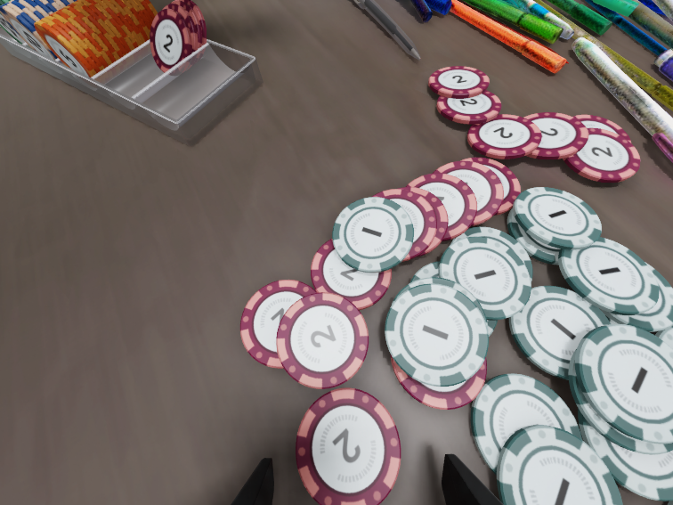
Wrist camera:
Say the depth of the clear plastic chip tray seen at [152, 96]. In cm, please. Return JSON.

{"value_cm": 17.9}

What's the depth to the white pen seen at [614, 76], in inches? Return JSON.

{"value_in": 7.1}

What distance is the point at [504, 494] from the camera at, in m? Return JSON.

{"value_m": 0.091}

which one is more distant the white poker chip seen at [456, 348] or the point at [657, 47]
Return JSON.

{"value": "point at [657, 47]"}

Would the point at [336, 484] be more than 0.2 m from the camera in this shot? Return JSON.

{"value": false}

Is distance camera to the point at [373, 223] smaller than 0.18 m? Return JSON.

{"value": true}

